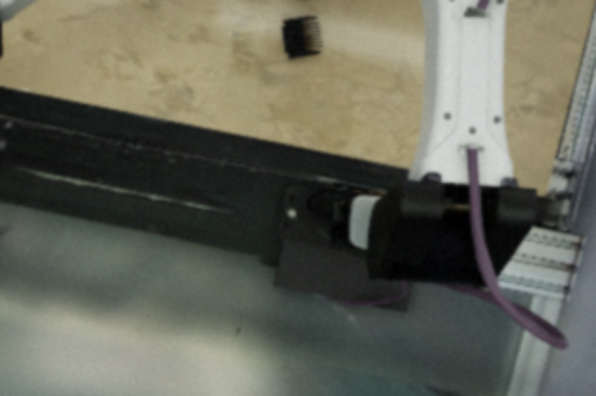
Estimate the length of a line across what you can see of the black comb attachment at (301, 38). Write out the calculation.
True size ≈ 4.9 cm
Edge pixels: (298, 17), (305, 56)
Size in pixels = √((305 − 298)² + (56 − 17)²) = 40 px
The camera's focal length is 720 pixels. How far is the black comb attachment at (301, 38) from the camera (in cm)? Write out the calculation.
Distance from the camera = focal length × true size ÷ size in pixels = 720 × 4.9 ÷ 40 = 88.2 cm
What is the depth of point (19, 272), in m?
0.975
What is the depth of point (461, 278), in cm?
55.1
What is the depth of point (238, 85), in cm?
94.4
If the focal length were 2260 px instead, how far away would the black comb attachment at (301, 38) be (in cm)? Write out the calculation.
Distance from the camera = focal length × true size ÷ size in pixels = 2260 × 4.9 ÷ 40 = 276.9 cm
